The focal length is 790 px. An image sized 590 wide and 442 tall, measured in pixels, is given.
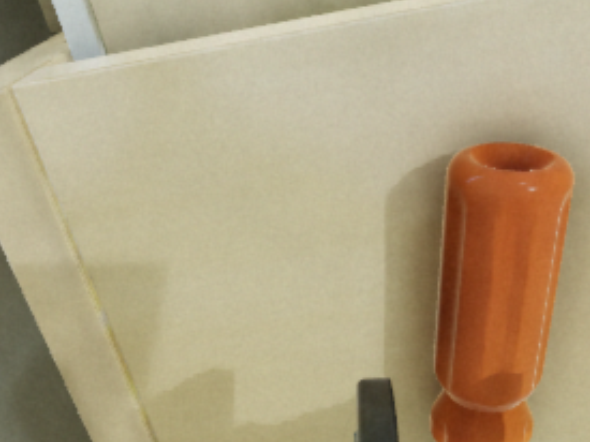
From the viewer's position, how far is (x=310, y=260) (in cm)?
21.9

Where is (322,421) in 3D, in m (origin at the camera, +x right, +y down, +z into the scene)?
(0.009, 0.063, 0.241)

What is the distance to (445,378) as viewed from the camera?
0.205m

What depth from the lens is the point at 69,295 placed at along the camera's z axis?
22.7cm

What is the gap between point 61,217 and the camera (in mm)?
219

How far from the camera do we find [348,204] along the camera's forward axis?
0.211m

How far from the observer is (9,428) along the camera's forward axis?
37.8cm

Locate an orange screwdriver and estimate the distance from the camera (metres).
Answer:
[479,415], 0.204 metres

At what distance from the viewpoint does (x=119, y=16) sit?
0.234 meters

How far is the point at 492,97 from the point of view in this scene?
196mm

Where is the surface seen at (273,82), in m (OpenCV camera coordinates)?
(-0.005, -0.033, 0.200)
